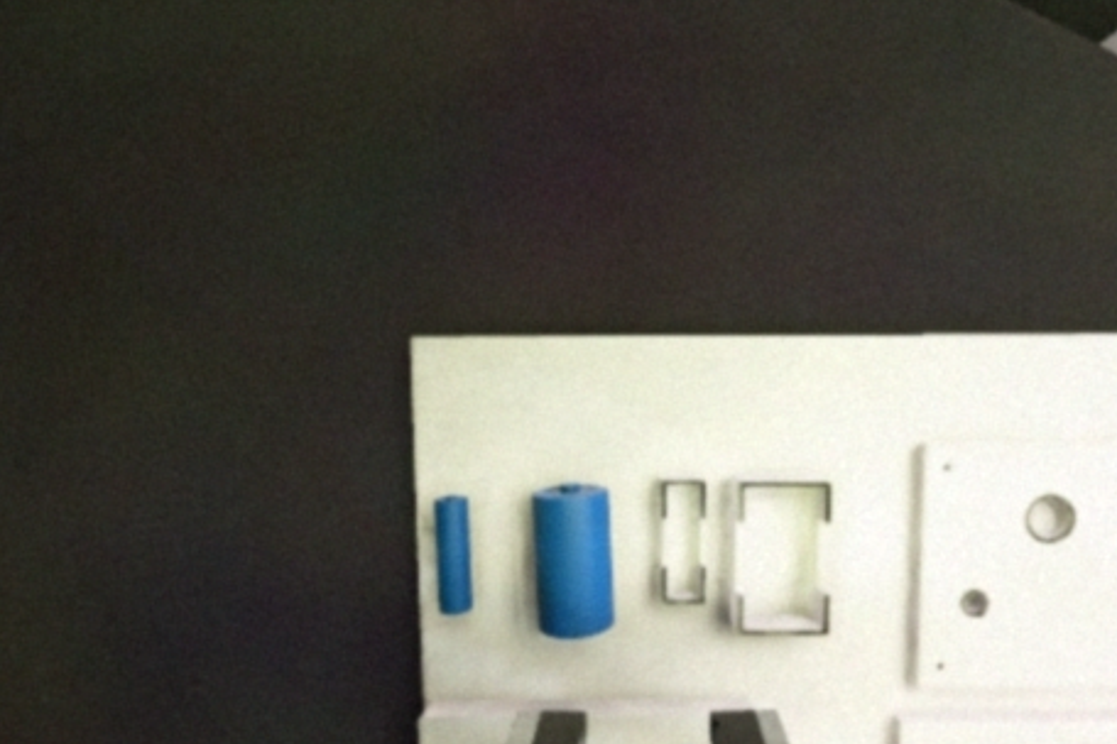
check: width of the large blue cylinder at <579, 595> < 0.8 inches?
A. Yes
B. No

B.

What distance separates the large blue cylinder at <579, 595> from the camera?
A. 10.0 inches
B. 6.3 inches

A.

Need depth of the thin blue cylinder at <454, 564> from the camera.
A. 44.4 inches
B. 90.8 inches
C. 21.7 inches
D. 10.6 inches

D.

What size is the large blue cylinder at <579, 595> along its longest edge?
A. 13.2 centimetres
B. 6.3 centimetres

B.

